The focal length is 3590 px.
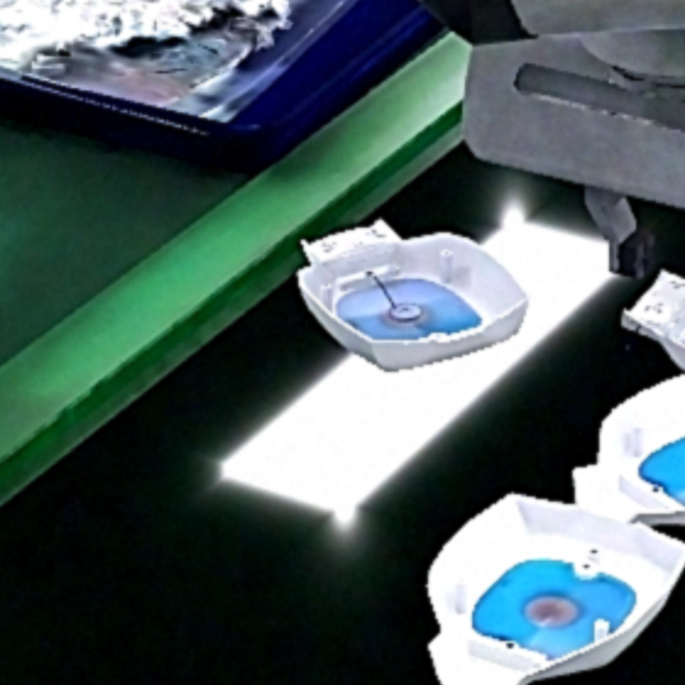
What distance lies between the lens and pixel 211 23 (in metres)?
1.858

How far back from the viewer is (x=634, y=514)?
1.471 meters

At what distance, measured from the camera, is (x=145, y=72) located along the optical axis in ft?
5.983

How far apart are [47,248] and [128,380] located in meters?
0.125

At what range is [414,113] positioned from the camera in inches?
71.14

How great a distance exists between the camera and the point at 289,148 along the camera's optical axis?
1770mm

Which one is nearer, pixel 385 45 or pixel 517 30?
pixel 517 30

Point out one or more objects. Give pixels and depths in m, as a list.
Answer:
- white block (669, 307): 1.615 m
- conveyor belt (199, 338): 1.637 m

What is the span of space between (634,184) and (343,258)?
159 mm

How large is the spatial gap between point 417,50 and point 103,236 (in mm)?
245

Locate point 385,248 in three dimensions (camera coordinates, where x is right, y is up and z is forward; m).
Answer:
(0.020, 0.044, 1.676)

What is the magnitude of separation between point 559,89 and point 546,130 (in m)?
0.021

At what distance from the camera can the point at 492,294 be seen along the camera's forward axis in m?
1.647

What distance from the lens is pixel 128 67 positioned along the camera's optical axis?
182.5 centimetres

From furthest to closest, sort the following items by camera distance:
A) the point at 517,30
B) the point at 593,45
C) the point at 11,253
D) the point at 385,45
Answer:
the point at 385,45
the point at 11,253
the point at 593,45
the point at 517,30

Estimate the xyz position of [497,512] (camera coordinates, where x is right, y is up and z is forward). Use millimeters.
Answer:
(64, -70, 1468)

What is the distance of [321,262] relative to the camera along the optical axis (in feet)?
5.457

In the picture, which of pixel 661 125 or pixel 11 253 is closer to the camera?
pixel 661 125
